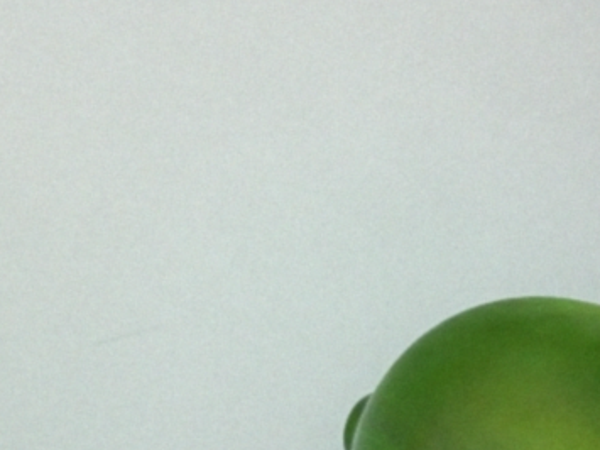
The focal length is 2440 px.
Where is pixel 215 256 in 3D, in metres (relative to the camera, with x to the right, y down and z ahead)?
(-0.017, 0.006, 0.488)

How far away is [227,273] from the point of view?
484 mm

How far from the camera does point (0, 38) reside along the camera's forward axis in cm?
55.3

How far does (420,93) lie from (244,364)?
90 millimetres

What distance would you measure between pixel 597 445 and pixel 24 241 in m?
0.18

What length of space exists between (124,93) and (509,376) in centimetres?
19.1

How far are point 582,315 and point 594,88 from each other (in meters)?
0.15

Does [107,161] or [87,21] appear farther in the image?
[87,21]

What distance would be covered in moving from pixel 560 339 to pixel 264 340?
0.11 metres

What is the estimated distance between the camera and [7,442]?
17.79 inches

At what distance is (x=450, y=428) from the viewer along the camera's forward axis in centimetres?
36.3

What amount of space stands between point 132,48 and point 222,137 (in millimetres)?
41

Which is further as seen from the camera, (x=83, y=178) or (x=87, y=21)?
(x=87, y=21)

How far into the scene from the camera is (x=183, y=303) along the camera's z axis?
1.568 ft

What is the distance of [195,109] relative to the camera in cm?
52.7

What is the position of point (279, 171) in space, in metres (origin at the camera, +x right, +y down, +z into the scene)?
(-0.004, -0.011, 0.508)

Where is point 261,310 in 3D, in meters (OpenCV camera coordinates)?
(-0.008, 0.017, 0.475)

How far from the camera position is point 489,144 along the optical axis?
50.9 centimetres

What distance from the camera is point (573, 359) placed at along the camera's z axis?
0.36 metres

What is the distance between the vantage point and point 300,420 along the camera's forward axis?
0.45m
